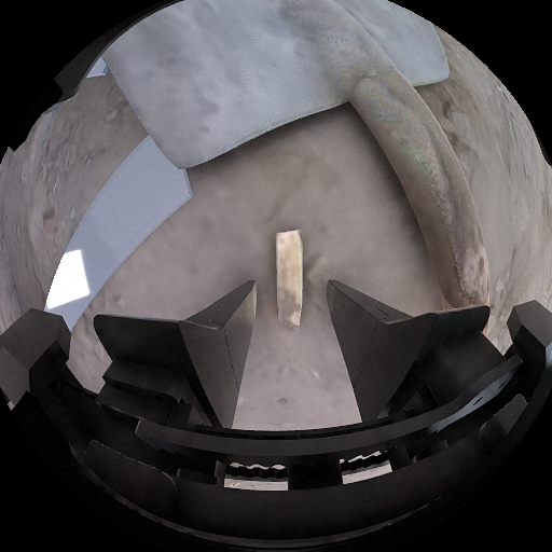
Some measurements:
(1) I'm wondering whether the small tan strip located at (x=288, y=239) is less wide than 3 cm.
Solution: Yes.
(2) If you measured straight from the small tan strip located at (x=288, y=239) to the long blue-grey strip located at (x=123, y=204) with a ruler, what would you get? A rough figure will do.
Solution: That's roughly 10 cm.
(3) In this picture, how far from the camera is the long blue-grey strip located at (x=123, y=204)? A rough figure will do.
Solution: I'd say 9 cm.
